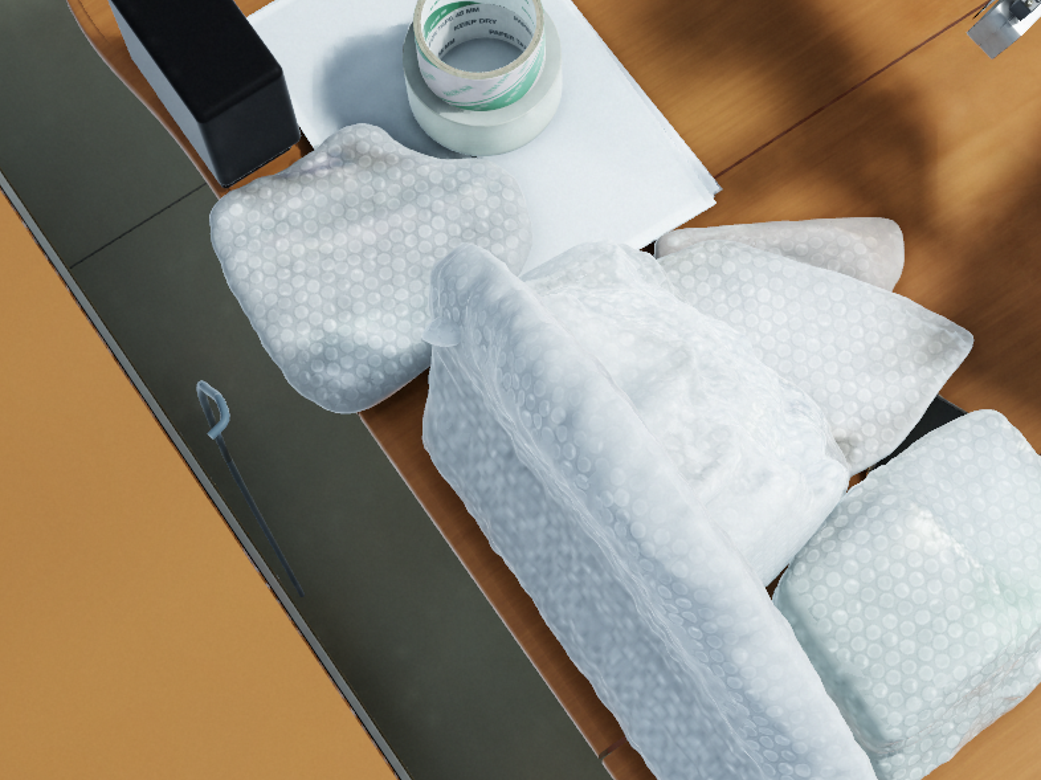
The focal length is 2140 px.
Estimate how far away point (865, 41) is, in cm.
152.3
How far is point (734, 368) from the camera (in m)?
1.310
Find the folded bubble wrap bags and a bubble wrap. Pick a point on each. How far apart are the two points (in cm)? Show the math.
Folded bubble wrap bags: at (921, 543), depth ~ 129.3 cm
Bubble wrap: at (359, 227), depth ~ 145.4 cm
Offset in the image plane ~ 41.5 cm
Depth offset = 145.4 - 129.3 = 16.1 cm
Total distance = sqrt(offset in the image plane**2 + depth offset**2) = sqrt(41.5**2 + 16.1**2) = 44.5 cm
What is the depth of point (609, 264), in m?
1.334
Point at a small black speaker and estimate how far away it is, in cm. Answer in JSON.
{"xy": [250, 131], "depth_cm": 142.0}
